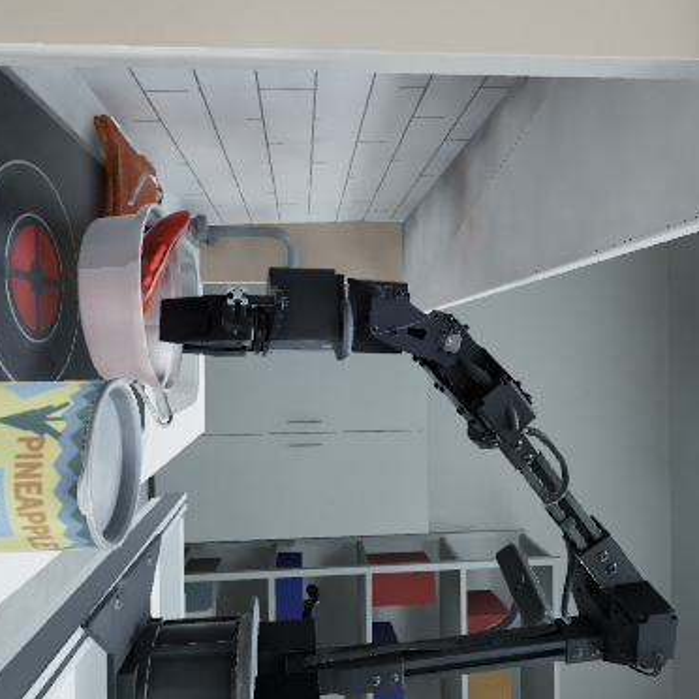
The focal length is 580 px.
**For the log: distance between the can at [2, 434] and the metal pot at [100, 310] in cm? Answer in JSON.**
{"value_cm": 8.1}

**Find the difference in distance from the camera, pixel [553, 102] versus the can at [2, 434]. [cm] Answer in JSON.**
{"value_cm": 13.3}

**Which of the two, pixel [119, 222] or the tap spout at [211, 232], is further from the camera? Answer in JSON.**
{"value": "tap spout at [211, 232]"}

